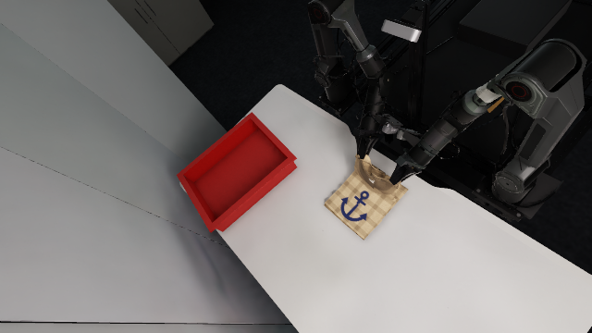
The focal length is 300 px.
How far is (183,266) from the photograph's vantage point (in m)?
0.956

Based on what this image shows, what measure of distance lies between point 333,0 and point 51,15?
2.938 ft

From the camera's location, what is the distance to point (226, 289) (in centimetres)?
111.3

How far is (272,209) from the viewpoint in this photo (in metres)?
1.041

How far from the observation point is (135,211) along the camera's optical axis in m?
0.944

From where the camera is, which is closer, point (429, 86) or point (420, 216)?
point (420, 216)

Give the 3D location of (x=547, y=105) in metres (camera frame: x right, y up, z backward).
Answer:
(0.394, 0.095, -0.471)

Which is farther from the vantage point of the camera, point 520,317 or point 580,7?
point 580,7

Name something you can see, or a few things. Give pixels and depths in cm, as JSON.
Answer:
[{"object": "tub", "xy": [241, 178], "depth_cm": 113.4}]

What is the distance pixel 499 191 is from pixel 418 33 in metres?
0.447

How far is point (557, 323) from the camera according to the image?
27.00 inches

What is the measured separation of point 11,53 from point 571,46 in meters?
1.223

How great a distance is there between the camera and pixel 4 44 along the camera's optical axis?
2.571ft

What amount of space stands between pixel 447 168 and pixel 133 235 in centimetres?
127.1

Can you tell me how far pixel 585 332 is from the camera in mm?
665

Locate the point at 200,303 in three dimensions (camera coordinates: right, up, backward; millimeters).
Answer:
(-282, -405, -885)

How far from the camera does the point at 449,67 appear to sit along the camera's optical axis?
1.065m

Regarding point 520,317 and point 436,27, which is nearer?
point 520,317
